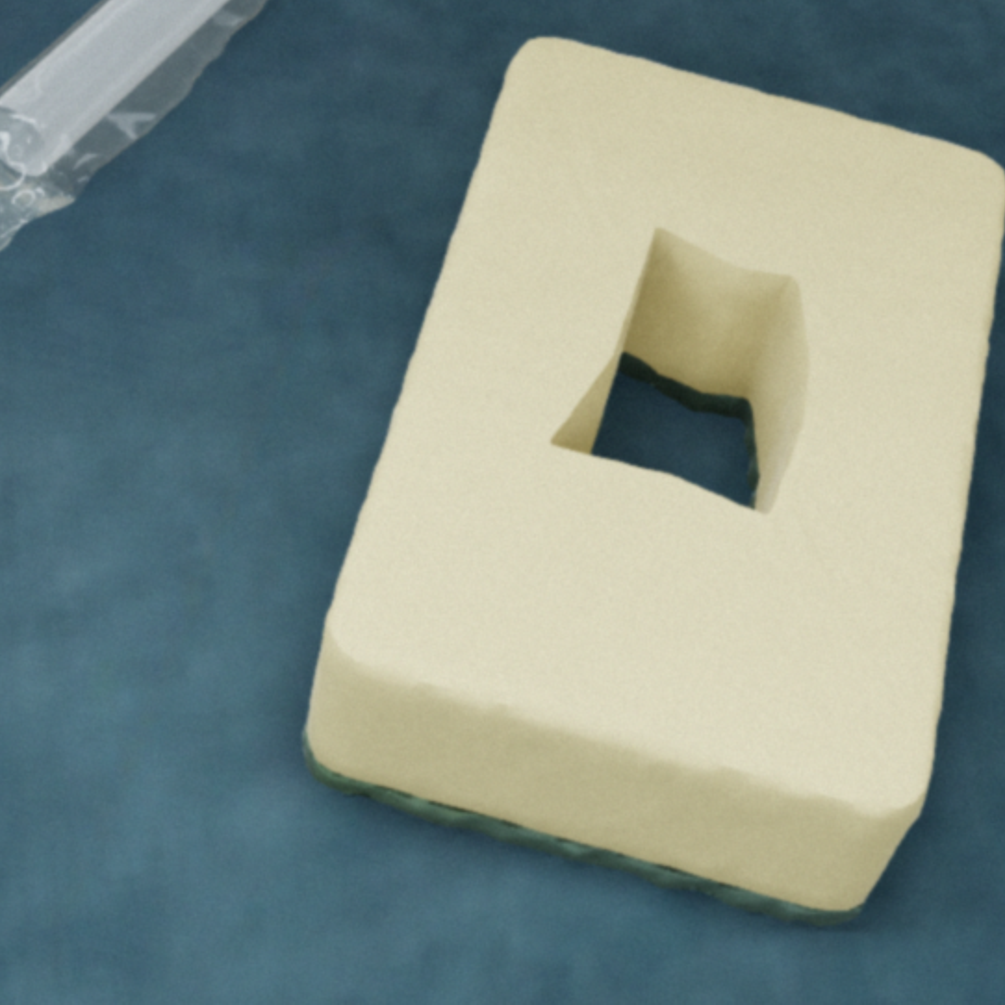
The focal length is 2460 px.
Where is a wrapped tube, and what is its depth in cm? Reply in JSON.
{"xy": [26, 173], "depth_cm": 33.6}
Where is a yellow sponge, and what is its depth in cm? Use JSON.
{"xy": [763, 223], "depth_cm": 32.3}
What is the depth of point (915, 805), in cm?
27.3
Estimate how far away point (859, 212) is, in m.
0.326
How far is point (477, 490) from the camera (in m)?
0.289
